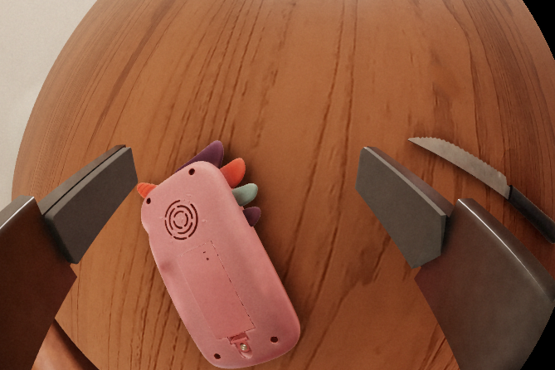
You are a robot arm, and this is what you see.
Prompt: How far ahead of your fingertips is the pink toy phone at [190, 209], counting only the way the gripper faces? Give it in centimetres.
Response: 3.6 centimetres

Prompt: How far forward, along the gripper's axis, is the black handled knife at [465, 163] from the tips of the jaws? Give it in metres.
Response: 0.026 metres

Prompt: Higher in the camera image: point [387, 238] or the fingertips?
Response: The fingertips

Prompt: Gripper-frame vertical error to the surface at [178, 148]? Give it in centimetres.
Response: 2.6 centimetres down

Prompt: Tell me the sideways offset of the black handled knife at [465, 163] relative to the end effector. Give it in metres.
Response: 0.147 metres right

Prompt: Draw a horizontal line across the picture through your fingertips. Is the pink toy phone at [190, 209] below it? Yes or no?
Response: Yes

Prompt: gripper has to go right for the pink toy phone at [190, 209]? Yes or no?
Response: No

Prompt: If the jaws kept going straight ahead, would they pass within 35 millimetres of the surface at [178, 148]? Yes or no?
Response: No

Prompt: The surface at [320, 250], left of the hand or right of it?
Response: Right

